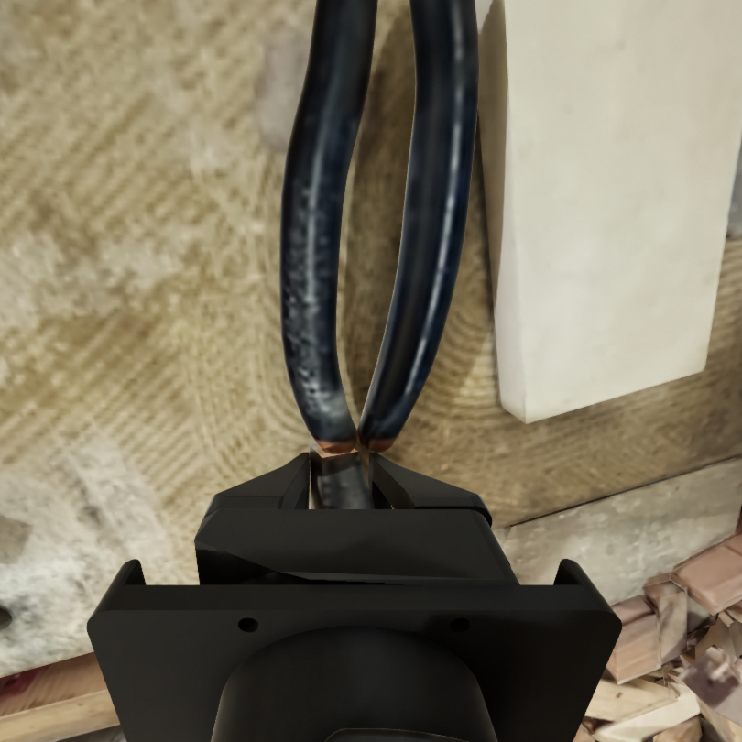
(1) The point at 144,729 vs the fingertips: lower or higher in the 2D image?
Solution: lower
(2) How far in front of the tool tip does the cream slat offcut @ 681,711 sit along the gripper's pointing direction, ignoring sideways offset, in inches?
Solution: 1.2
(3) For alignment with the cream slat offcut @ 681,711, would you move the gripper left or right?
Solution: right
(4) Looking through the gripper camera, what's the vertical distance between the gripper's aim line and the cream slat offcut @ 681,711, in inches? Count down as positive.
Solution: 9.5
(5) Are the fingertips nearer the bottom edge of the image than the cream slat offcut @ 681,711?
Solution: no
